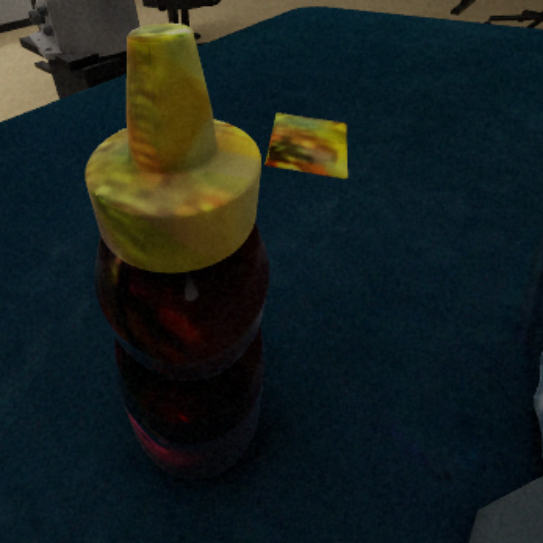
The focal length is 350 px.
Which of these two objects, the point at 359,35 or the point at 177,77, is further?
the point at 359,35

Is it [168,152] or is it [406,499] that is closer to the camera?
[168,152]

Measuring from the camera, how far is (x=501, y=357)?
209 mm

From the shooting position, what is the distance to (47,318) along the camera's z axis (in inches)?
7.09

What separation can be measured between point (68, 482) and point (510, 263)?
0.248 meters

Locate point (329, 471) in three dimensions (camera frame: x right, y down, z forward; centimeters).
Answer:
(1.5, 6.6, 16.9)

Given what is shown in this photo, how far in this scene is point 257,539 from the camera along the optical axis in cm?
15.3

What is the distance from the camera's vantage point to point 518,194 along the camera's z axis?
287 mm

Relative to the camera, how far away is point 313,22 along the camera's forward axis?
55.8cm

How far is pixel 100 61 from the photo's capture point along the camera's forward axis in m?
0.409

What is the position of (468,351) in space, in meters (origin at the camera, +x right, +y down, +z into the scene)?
(0.083, 0.026, 0.208)

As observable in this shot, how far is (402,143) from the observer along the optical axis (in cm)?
31.9

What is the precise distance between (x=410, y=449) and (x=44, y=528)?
139mm

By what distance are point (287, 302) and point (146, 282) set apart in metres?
0.135

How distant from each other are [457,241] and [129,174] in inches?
9.17

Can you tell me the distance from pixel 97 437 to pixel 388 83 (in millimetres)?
429

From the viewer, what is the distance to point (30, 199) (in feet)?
0.748

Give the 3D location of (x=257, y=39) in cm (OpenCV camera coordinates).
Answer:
(-2.1, -37.9, 48.9)

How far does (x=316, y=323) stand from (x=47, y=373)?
0.442 feet

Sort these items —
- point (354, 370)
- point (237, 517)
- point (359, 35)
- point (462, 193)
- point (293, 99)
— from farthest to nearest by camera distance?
point (359, 35), point (293, 99), point (462, 193), point (354, 370), point (237, 517)

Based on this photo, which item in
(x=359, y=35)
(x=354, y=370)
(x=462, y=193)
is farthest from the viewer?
(x=359, y=35)

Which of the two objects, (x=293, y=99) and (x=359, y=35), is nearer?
(x=293, y=99)

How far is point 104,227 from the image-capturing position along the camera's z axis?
66 mm
